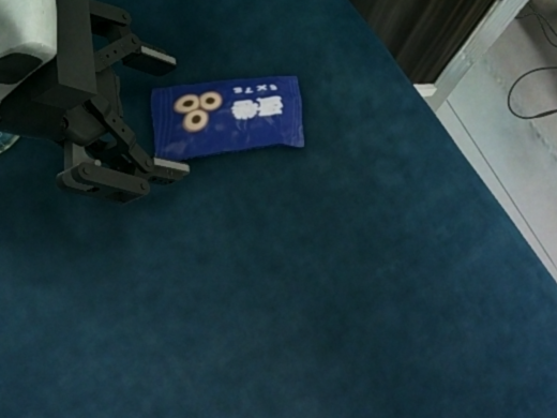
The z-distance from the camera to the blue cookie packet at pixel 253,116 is 24 in.
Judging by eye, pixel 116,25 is 22 in from the camera.
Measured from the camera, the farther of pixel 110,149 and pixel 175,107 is pixel 175,107.
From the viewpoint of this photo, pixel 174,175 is 22 in away.
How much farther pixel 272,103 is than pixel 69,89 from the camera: 8 in.
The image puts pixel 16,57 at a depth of 15 in.
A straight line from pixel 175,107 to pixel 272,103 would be 3 in long.
